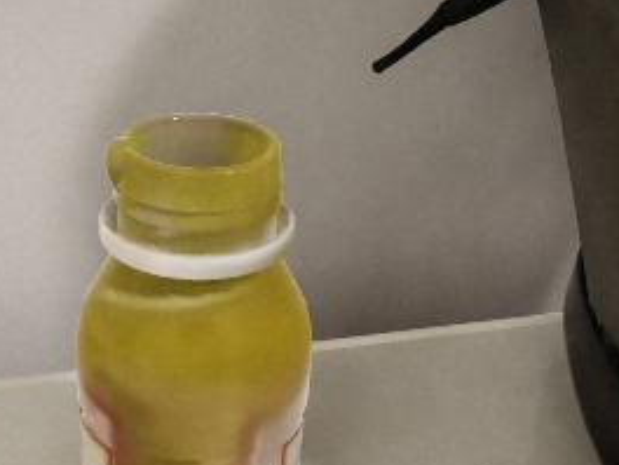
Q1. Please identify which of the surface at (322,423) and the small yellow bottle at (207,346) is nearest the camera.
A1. The small yellow bottle at (207,346).

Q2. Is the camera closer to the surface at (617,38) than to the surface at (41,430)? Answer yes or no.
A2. Yes.

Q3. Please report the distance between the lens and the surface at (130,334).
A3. 151 mm.

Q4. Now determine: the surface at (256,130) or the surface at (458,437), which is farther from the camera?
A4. The surface at (458,437).

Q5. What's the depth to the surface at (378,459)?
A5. 214 mm.

